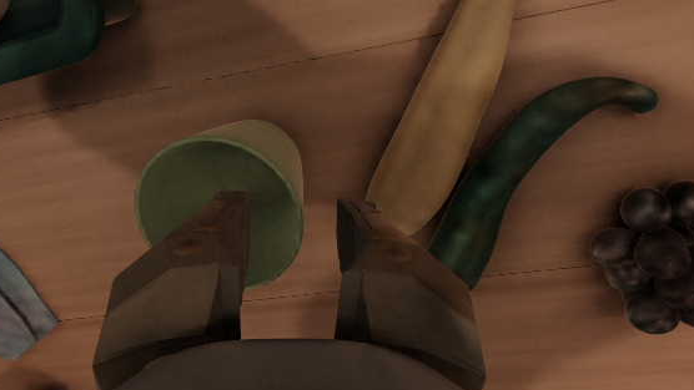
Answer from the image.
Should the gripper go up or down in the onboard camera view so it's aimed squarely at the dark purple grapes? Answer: Down.
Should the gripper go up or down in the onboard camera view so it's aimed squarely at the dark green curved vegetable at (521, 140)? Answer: Up.
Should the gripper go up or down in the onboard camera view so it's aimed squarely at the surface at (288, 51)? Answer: Up.
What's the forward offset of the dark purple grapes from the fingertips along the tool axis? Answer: 0.030 meters.
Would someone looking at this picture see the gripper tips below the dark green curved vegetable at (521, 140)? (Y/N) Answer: Y.
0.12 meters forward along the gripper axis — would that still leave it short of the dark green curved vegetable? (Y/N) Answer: N.
